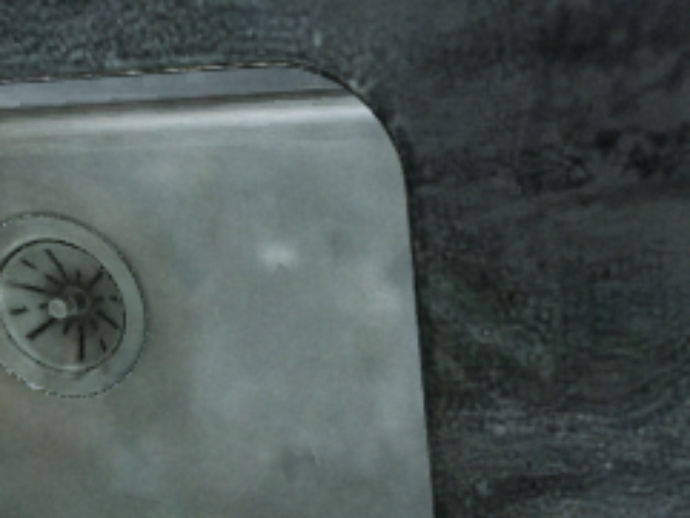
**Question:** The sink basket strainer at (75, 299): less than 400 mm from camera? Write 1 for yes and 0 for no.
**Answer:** 0

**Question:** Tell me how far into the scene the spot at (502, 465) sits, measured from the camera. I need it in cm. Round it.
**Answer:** 25 cm

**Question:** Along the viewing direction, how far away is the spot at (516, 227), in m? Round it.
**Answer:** 0.23 m

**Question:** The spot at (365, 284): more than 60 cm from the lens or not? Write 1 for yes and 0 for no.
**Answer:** 0

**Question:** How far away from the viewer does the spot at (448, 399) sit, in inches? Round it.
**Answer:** 10 in

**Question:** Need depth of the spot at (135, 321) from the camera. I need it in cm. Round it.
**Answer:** 46 cm

